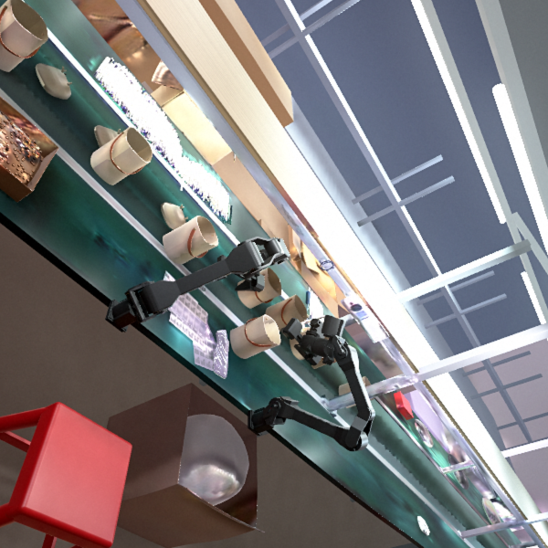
Which of the point at (x=221, y=534) and the beige container at (x=197, y=237) is at the front, depth-wise?
Answer: The beige container at (x=197, y=237)
Which of the point at (x=159, y=467) and the point at (x=133, y=310) is at the front, depth-wise?
Answer: The point at (x=133, y=310)
Which of the point at (x=209, y=152) and the point at (x=216, y=487) is at the front, depth-wise?
Answer: The point at (x=216, y=487)
Which of the label sheets at (x=196, y=314) and the point at (x=170, y=102) is at the front, depth-wise?
Answer: The label sheets at (x=196, y=314)
Compute the depth of the small beige lid at (x=170, y=211) in camera coordinates.
Answer: 1.66 m
How far does the point at (x=178, y=258) lie from the point of view of this shot?
Answer: 1.57 m
Measure the straight-line distance from the point at (x=133, y=310) to the beige container at (x=197, y=237).
Answer: 0.40 m
Compute the norm of the vector from the label sheets at (x=196, y=314) to the point at (x=178, y=258).
Answer: 0.19 m
